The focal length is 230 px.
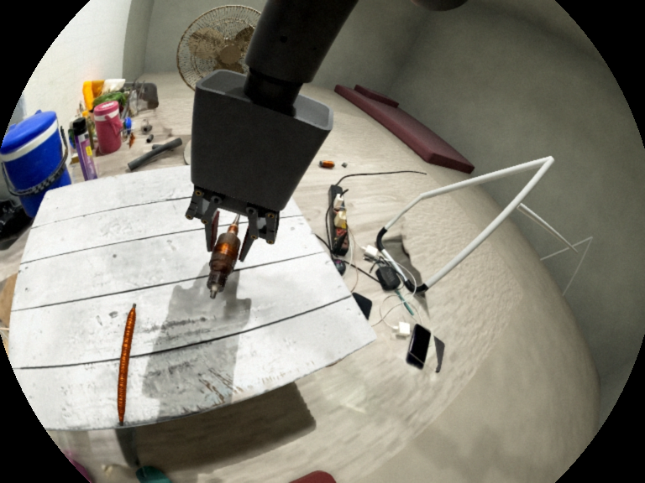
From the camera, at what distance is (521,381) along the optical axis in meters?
0.681

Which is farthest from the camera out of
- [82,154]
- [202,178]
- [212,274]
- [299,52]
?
[82,154]

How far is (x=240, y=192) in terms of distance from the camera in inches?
7.25

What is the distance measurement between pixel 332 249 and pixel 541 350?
151.0 cm

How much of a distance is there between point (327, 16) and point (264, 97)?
0.200ft

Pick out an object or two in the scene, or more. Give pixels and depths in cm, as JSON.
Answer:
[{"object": "large blue water cooler", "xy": [68, 182], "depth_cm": 43.0}, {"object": "black phone", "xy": [417, 345], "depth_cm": 65.9}, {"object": "pink water jug", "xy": [108, 141], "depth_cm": 68.0}, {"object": "long grey pipe", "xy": [162, 150], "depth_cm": 79.8}, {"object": "beige floor fan", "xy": [226, 51], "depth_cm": 58.8}, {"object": "brown motor rotor", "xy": [220, 267], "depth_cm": 26.2}]

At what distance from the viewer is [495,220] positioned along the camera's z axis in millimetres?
657

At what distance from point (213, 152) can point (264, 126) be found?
0.155 feet

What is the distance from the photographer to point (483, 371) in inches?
26.56

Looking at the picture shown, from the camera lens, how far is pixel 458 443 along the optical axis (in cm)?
45.3

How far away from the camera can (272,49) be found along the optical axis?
8.9 cm

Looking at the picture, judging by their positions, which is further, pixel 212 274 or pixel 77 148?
pixel 77 148

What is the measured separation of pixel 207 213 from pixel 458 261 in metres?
0.799

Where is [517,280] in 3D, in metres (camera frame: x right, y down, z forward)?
(1.455, 0.291, 1.274)

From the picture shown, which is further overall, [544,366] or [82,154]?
[544,366]

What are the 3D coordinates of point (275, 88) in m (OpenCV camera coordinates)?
(-0.027, -0.090, 0.113)

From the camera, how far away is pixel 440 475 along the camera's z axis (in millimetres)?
370

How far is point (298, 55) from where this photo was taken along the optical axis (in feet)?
0.307
